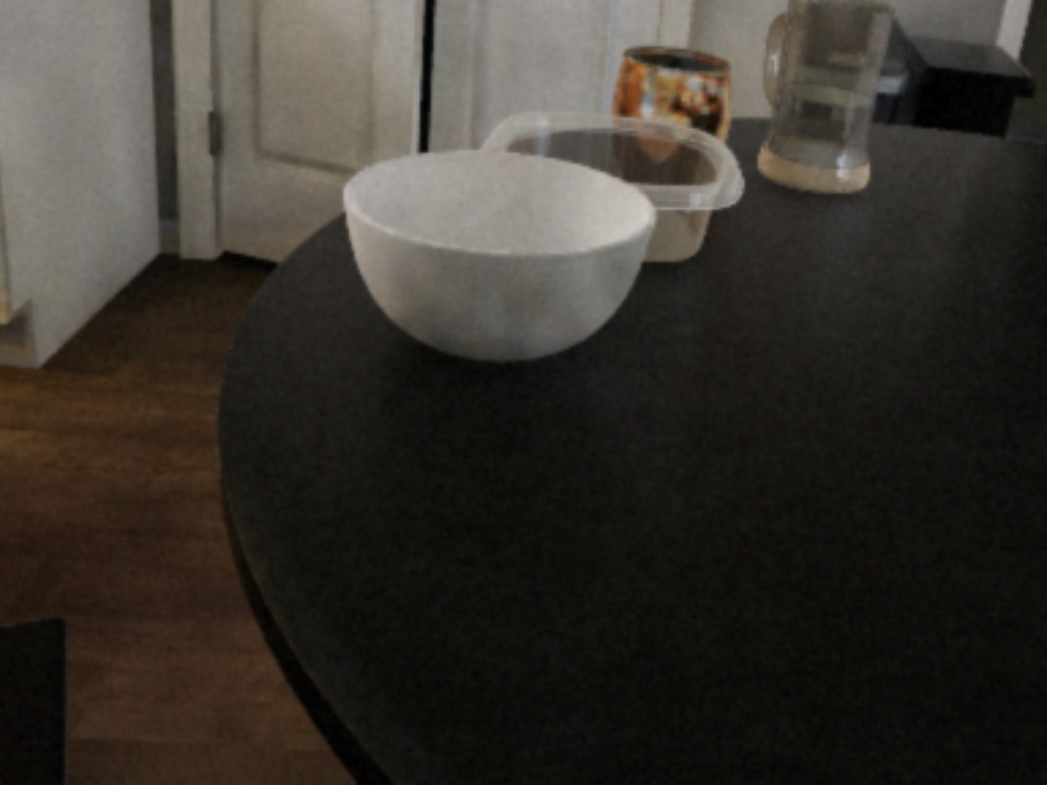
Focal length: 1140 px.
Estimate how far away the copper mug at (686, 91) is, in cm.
86.9
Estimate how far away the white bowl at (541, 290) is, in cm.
56.2
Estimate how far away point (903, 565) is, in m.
0.479
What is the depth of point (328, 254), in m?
0.706
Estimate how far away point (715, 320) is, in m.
0.686
